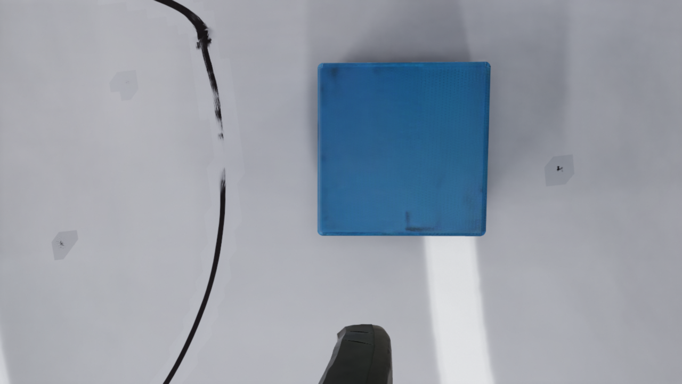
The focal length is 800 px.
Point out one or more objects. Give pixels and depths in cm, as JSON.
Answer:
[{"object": "blue cube", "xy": [403, 129], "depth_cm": 23.0}]

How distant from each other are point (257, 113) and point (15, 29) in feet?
0.297

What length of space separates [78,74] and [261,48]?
6.6 centimetres

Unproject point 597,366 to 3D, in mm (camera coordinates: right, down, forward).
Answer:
(92, 62, 287)

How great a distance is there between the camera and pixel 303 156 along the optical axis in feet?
0.925

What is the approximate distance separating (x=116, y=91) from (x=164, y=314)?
8.2cm

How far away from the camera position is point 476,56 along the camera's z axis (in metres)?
0.275

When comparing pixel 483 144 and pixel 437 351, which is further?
pixel 437 351

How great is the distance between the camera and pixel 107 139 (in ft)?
0.936

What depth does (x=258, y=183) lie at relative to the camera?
28.4cm

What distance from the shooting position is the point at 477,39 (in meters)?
0.274

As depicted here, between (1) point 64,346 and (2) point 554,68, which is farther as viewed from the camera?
(1) point 64,346

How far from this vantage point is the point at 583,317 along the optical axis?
0.935ft

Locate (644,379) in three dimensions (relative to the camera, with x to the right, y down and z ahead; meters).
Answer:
(0.109, 0.067, 0.287)

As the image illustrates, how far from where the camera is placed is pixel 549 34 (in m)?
0.273

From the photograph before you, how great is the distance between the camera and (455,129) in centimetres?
22.9

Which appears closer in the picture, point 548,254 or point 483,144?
point 483,144

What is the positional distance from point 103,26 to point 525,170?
156mm
